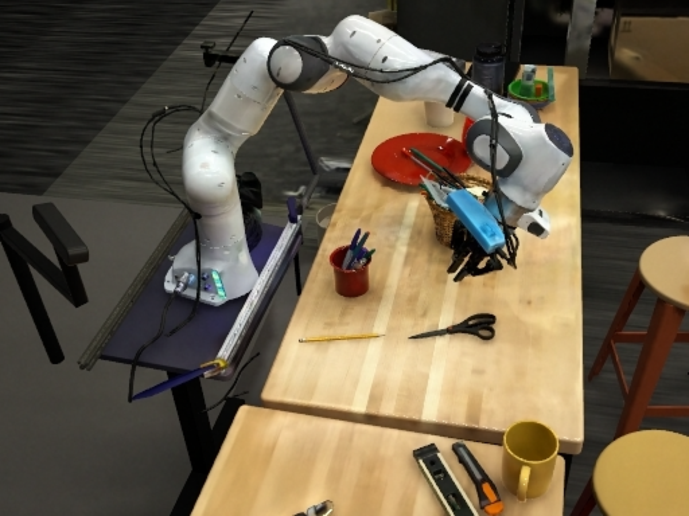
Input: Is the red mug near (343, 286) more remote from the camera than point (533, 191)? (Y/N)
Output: Y
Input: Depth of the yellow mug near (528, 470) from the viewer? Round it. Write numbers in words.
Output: Four feet
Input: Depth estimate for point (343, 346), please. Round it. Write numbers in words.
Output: Five feet
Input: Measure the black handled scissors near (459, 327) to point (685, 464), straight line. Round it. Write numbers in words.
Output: Two feet
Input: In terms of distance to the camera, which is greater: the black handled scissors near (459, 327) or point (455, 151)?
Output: Point (455, 151)
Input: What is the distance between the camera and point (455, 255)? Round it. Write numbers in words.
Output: Five feet
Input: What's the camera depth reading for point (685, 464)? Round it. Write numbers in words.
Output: Six feet
